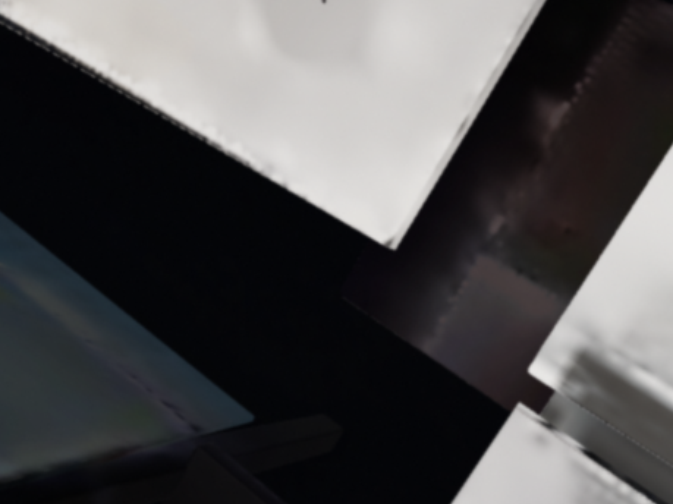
Q: what depth is the spot at <569, 150> at
[m]
A: approximately 0.645 m
Q: From the viewpoint of this shot, is the spot at <474, 346> under 1.3 m away? True or false?
A: true
Q: Would the spot at <657, 22> be more than 1 m from the camera in this shot? True or false?
A: false
Q: the depth at the spot at <431, 219>, in m?
A: approximately 0.683 m
Q: What's the depth of the spot at <518, 139> in this frame, in m?
A: approximately 0.661 m
Q: Estimate the real-world distance between the spot at <518, 139> and the spot at <431, 219>. [m]
A: approximately 0.094 m
